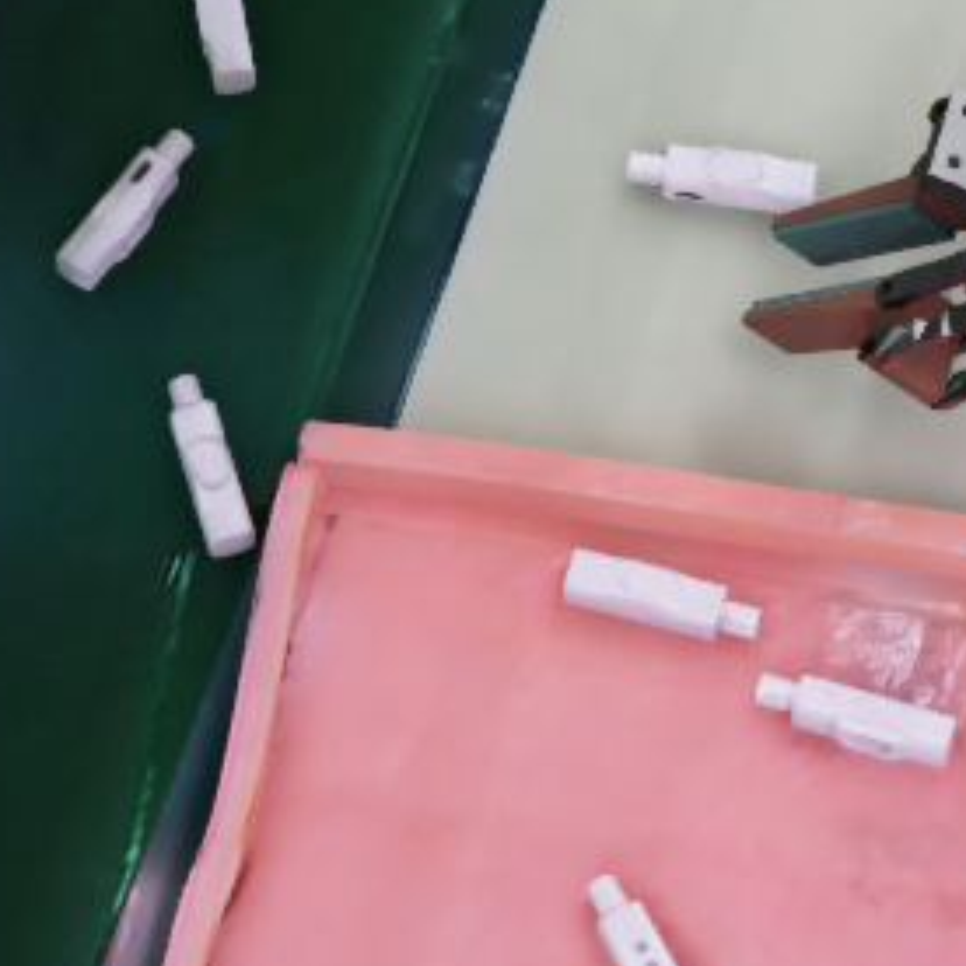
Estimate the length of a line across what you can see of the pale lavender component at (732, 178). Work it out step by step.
Actual span ≈ 5.7 cm
Opposite edges: (627, 164), (815, 189)
Apparent span = sqrt((815 - 627)^2 + (189 - 164)^2) = 190 px
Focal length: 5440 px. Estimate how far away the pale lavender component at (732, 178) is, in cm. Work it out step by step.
Depth = focal length * actual span / apparent span = 5440 * 5.7 / 190 = 163.2 cm
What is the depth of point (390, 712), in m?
1.549
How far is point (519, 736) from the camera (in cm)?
154.5
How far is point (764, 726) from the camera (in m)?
1.546
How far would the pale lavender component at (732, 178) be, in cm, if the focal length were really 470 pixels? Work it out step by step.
Depth = focal length * actual span / apparent span = 470 * 5.7 / 190 = 14.1 cm
